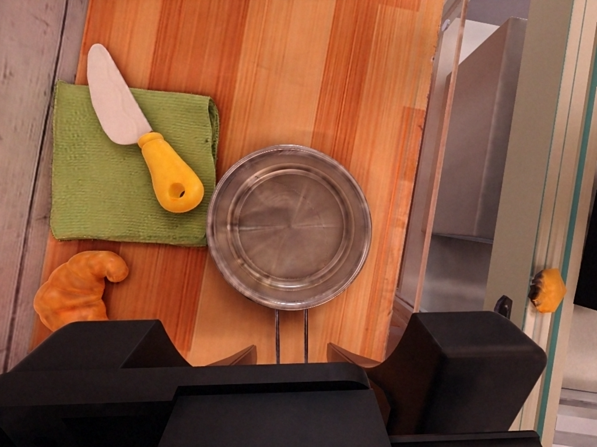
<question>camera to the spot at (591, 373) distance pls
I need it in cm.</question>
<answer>22.7</answer>
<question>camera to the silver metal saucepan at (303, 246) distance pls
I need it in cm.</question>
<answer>16.9</answer>
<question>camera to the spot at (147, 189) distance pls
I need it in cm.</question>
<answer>15.8</answer>
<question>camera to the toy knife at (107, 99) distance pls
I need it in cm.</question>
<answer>15.2</answer>
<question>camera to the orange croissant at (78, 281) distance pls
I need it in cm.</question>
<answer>14.6</answer>
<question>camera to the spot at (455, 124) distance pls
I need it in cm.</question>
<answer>45.0</answer>
